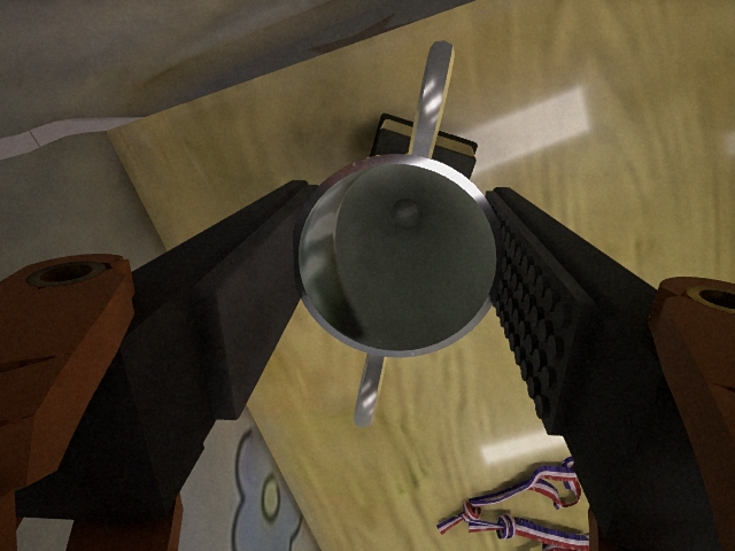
<question>Distance between the point at column 557, row 224 and the striped medal ribbon at column 541, row 484 please
Report lengths in cm.</question>
<answer>26.9</answer>
<question>Distance between the silver trophy cup at column 416, row 261 and the point at column 400, row 78 please
Report lengths in cm.</question>
<answer>11.6</answer>
<question>Distance between the point at column 173, row 183 and the point at column 103, row 229 please
Report lengths in cm.</question>
<answer>4.0</answer>
<question>Distance between the point at column 361, row 423 and the point at column 487, row 67 please
Report lengths in cm.</question>
<answer>17.4</answer>
<question>Which is more close to camera, the silver trophy cup at column 416, row 261 or the striped medal ribbon at column 541, row 484?</question>
<answer>silver trophy cup</answer>
